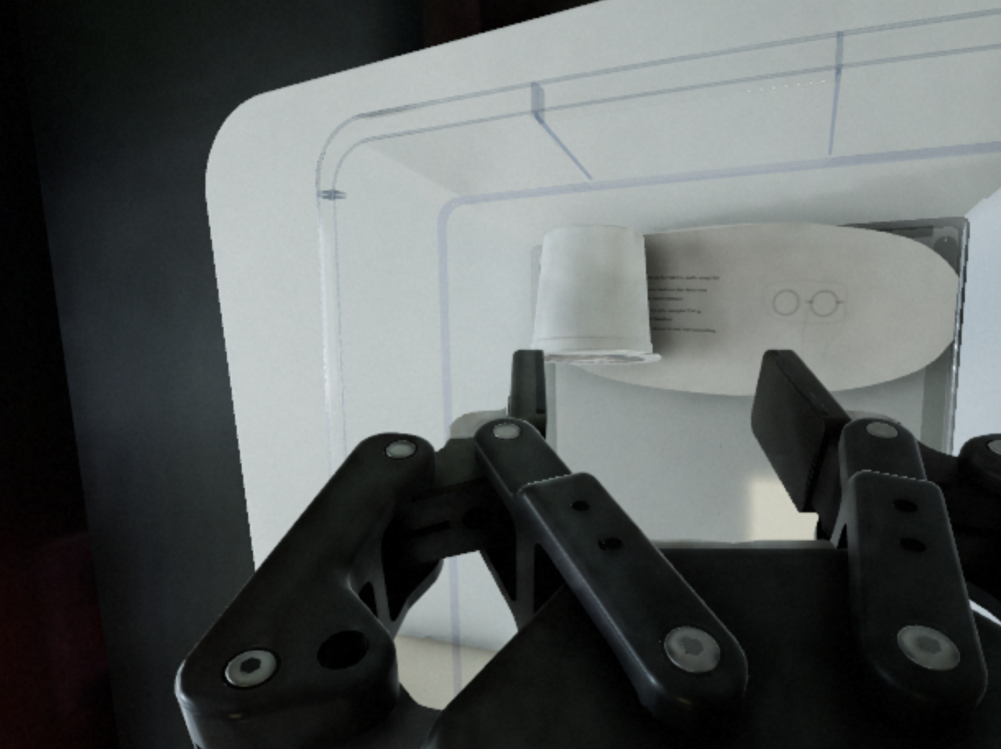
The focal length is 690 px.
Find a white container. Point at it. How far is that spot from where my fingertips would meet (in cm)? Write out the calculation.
Where the fingertips would meet: pixel (646, 379), depth ≈ 17.0 cm
White container: pixel (581, 266), depth ≈ 23.6 cm
Ahead = object depth − fingertip depth = 23.6 − 17.0 = 6.6 cm
Right of the fingertips ≈ -1.0 cm
Down from the fingertips ≈ -4.4 cm
Straight-line distance = √(ahead² + right² + down²) = √(6.6² + (-1.0)² + (-4.4)²) = 8.0 cm
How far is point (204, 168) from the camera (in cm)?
67.3
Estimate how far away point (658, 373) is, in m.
0.272
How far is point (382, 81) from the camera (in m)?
0.306
